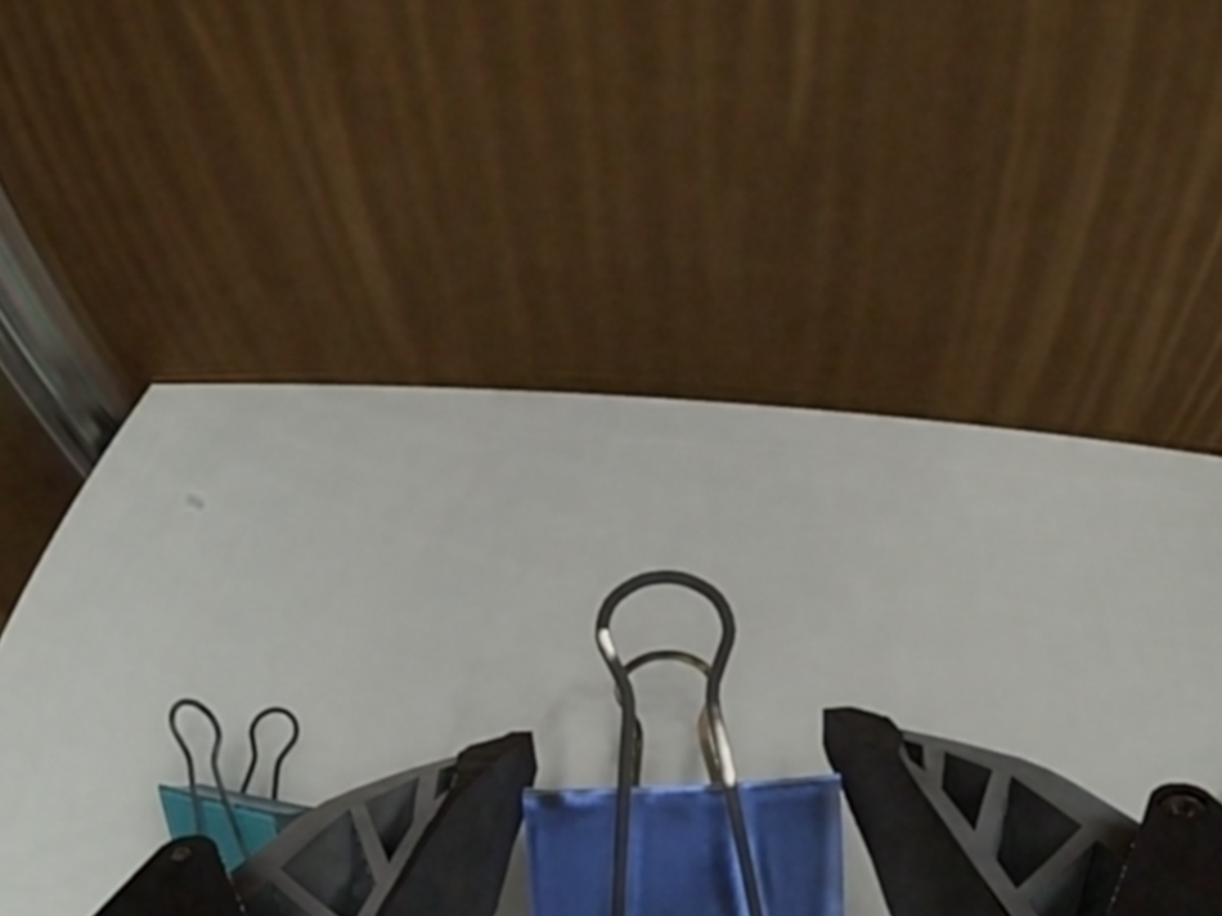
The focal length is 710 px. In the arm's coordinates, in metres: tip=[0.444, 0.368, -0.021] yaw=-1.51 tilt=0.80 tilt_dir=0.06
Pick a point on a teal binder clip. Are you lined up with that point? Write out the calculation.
Teal binder clip: pixel (234, 820)
Spot straight below the gripper: (690, 824)
Offset right in the image ~ -0.113 m
Offset up in the image ~ -0.007 m
Image right, in the arm's axes = (cos(yaw), sin(yaw)) = (cos(-1.51), sin(-1.51)) = (0.061, -0.998)
Image up, in the arm's axes = (-sin(yaw), cos(yaw)) = (0.998, 0.061)
Move = offset right * image right + offset up * image up = -0.113 * (0.061, -0.998) + (-0.007) * (0.998, 0.061) = (-0.014, 0.112) m
Goal = tip + move = (0.444, 0.368) + (-0.014, 0.112) = (0.430, 0.480) m
Length of the move = sqrt((-0.014)**2 + 0.112**2) = 0.113 m
Lined up (within 0.02 m)? 0.113 >= 0.02, so no
